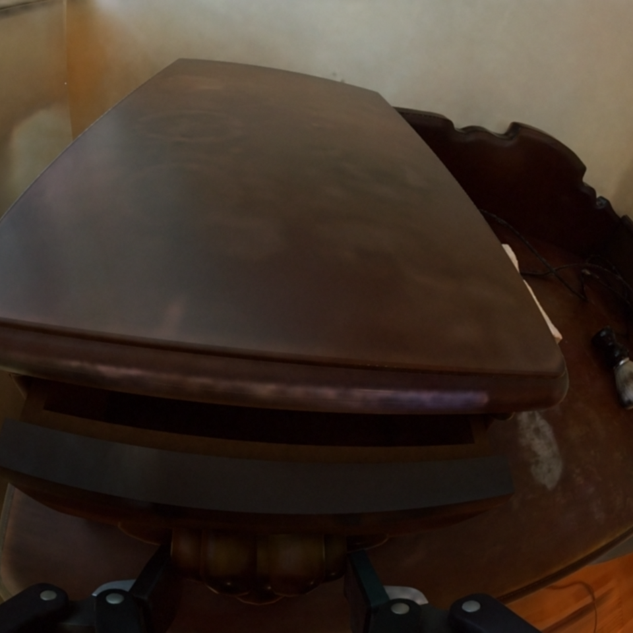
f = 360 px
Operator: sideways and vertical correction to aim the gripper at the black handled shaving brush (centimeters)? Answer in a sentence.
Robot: You point straight at the black handled shaving brush after moving 40.7 centimetres to the right and 4.1 centimetres up.
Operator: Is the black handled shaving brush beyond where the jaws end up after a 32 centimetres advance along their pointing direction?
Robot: No
